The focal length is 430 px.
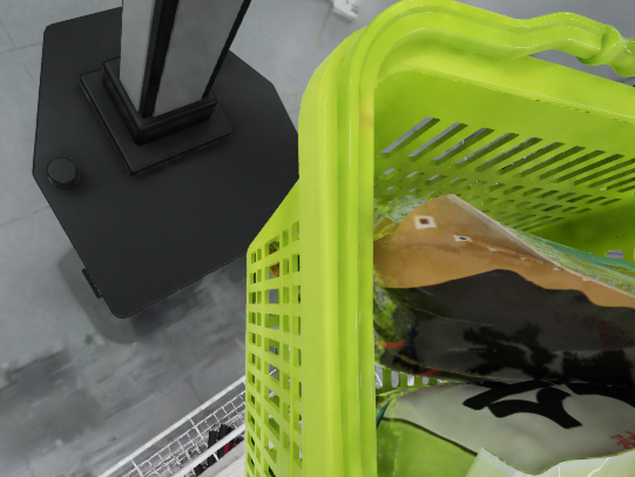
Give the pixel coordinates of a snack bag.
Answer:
(521, 286)

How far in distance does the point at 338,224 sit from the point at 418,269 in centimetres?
3.0

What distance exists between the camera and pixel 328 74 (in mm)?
108

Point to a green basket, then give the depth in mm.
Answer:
(417, 44), 121 mm

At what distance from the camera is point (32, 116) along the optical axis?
3.492 feet

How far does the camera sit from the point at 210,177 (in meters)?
0.960

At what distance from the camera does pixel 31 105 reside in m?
1.068

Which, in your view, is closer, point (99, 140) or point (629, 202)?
point (629, 202)

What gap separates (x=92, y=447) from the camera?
1000mm

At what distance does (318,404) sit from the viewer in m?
0.100

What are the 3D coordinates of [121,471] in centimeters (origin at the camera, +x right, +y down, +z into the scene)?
(-51.4, 60.3, 102.0)

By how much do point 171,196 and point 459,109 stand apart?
0.854m

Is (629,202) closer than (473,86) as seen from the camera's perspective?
No

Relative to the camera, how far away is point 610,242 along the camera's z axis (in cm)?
27.6

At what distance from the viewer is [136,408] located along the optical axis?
3.481 feet

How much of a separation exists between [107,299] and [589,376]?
85.0 centimetres

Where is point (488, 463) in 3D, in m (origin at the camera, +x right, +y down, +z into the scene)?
(0.034, 0.046, 0.088)

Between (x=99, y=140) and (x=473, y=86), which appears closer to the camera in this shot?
(x=473, y=86)

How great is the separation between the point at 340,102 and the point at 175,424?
108.8 centimetres
